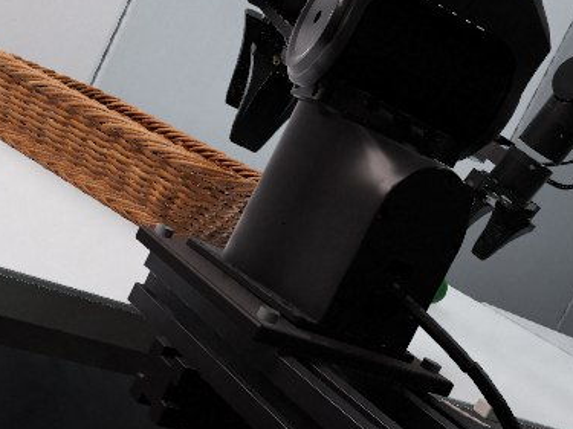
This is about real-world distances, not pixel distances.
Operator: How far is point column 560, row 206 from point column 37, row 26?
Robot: ~1146 millimeters
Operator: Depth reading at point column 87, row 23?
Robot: ~1161 millimeters
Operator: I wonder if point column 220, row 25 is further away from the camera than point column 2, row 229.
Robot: Yes
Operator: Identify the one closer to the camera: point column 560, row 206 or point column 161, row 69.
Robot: Point column 161, row 69
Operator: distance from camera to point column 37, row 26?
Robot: ~1123 millimeters
